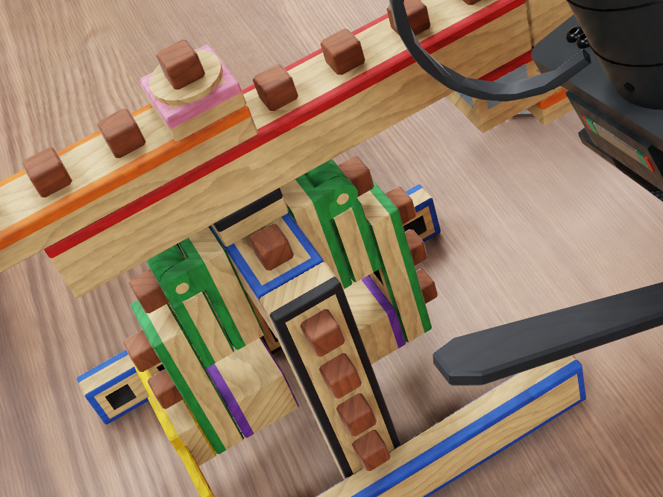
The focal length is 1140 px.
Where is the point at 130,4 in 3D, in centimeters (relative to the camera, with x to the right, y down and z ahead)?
(-15.9, -19.4, 90.6)

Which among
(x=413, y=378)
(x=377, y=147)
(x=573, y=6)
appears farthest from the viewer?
(x=377, y=147)

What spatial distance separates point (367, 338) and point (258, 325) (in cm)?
6.9

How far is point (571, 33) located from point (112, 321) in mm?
429

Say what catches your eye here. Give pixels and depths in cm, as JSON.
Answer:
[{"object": "main rotor", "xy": [590, 332], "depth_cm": 32.2}, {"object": "green-edged wooden block", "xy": [193, 387], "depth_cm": 53.3}, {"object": "orange-trimmed wooden beam", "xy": [2, 238], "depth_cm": 43.0}, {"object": "black-edged wooden bar", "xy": [310, 302], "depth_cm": 46.0}, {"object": "pink-topped block", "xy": [193, 104], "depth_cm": 43.3}]

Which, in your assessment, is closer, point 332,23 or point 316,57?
point 316,57

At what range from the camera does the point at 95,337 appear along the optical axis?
69.0 cm

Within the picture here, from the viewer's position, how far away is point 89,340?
689 mm

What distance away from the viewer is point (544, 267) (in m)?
0.64

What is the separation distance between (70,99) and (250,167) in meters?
0.42

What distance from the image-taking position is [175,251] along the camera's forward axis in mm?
497

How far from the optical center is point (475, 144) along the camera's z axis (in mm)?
719

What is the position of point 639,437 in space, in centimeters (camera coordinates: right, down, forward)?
(15.2, 9.3, 56.3)

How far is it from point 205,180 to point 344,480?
0.577 feet

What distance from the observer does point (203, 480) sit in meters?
0.54

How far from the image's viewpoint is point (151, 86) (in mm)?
442

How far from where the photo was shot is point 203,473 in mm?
610

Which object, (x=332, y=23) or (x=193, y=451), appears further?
(x=332, y=23)
